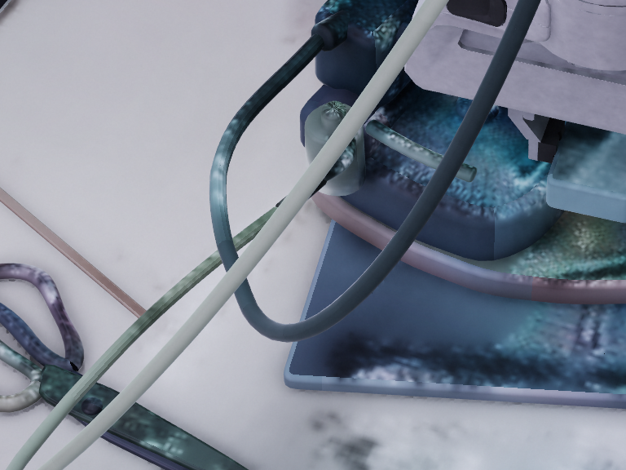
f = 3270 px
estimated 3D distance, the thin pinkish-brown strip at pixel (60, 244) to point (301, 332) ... 0.39 meters
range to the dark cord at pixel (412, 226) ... 1.42 meters
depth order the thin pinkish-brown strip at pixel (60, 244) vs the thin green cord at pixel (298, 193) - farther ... the thin pinkish-brown strip
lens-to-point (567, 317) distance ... 1.82 meters
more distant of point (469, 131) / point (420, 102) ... point (420, 102)
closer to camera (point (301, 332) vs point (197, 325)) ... point (197, 325)
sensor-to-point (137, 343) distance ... 1.83 meters
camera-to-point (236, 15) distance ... 1.99 meters
